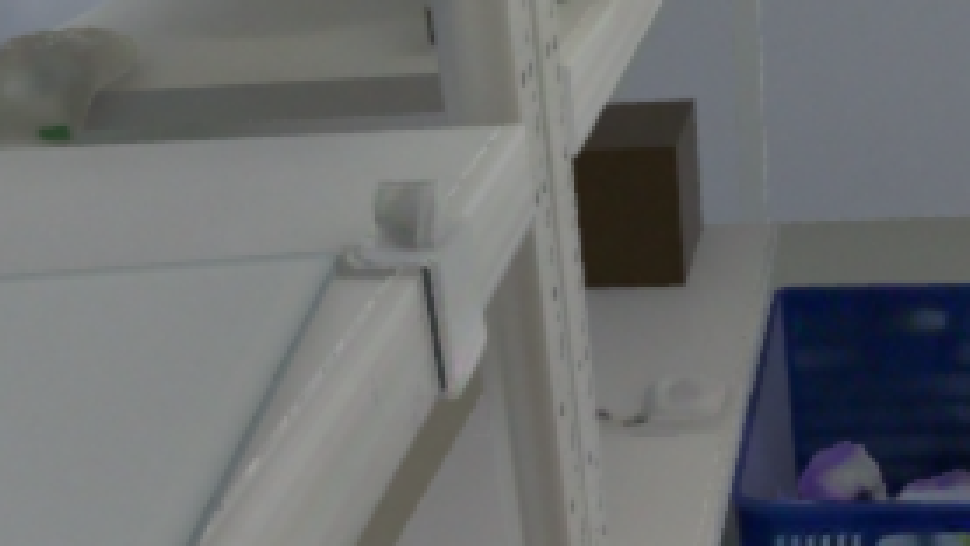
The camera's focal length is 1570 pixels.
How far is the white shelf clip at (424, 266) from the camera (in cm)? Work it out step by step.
True size ≈ 8.3 cm
Edge pixels: (373, 189), (483, 355)
Size in the image = √((483 - 373)² + (355 - 189)²) = 199 px
Depth = focal length × true size / size in the image = 1570 × 8.3 / 199 = 65.5 cm
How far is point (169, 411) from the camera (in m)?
0.492
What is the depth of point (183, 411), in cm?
49.1
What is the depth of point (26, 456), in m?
0.472
